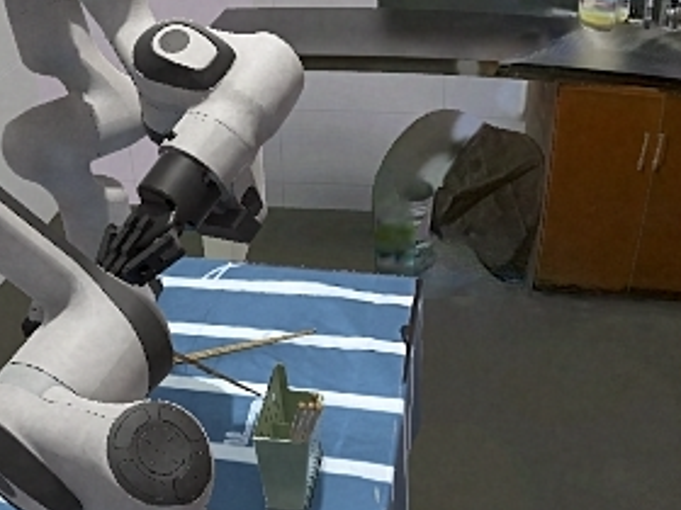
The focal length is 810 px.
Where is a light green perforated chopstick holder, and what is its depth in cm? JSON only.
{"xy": [271, 452], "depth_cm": 93.9}
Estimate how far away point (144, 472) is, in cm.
48.7
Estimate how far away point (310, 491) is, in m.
1.030
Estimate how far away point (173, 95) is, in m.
0.805
